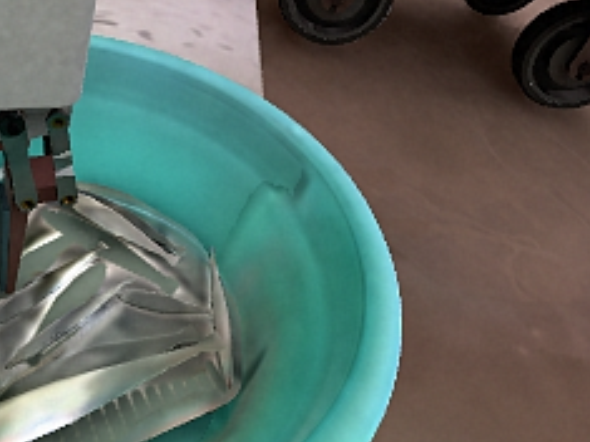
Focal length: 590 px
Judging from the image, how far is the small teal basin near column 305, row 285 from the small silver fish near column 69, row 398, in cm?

About 13.1 cm apart.

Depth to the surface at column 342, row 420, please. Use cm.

About 22.2 cm.

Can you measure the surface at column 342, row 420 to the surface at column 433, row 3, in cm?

~117.5 cm

